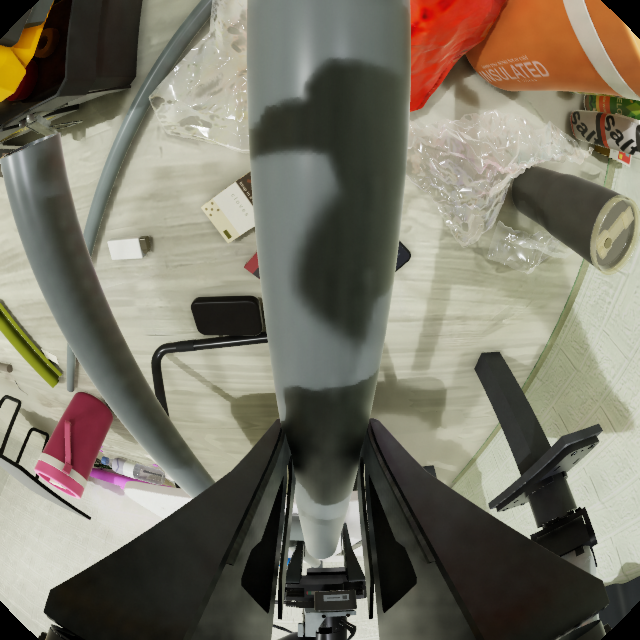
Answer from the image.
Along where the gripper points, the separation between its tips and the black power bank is 311 mm.
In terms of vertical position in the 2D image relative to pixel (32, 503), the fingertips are further up.
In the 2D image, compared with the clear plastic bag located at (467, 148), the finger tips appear lower.
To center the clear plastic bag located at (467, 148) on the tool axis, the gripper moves 144 mm to the right and 133 mm up.
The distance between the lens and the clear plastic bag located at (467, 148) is 229 mm.
